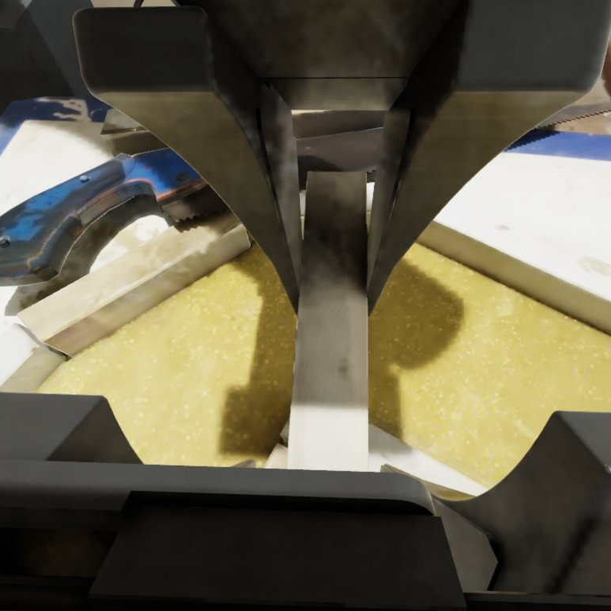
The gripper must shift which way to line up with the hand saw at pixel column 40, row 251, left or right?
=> Left.
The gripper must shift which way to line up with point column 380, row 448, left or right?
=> Right.
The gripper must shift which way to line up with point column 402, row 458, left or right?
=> Right.
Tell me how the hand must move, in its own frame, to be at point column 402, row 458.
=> Right by 4.0cm, down by 2.0cm and forward by 2.4cm.
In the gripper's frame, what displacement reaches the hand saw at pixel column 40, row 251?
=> Left by 15.9cm, up by 5.9cm and forward by 9.7cm.
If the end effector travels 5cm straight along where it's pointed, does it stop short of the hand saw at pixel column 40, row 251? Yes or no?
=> Yes.
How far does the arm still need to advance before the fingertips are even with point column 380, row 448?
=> 2.8cm.
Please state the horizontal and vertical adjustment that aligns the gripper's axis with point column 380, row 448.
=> Right by 3.0cm and down by 1.7cm.
